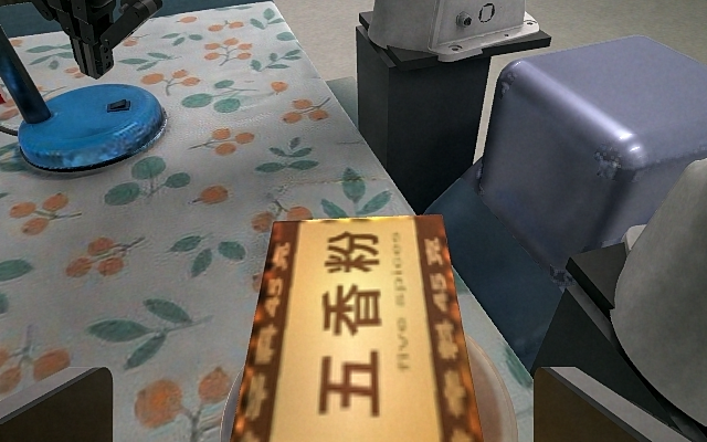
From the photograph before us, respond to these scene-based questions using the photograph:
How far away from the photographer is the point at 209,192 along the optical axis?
41.2cm

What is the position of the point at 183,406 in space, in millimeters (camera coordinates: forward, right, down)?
(272, -96, 105)

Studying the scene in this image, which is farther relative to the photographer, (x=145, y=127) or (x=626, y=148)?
(x=145, y=127)

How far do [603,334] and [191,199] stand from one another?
12.81 inches

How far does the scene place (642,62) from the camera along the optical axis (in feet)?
1.648

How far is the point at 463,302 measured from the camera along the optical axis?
0.319 metres

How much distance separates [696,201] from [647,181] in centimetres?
18.6

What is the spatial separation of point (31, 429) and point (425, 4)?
1.879 feet

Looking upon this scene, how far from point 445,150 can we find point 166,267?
462 millimetres

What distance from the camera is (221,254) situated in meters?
0.358

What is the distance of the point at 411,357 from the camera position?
0.393 feet

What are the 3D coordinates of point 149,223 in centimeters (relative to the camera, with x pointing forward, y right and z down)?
(38.5, -16.4, 0.2)

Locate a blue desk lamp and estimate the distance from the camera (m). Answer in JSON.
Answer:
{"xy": [94, 127], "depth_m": 0.447}

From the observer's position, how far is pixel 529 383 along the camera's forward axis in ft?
0.905

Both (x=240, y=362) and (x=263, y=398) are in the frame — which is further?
(x=240, y=362)

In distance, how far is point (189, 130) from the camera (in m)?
0.486

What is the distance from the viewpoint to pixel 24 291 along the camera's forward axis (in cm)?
33.7

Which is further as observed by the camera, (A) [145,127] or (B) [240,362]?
(A) [145,127]
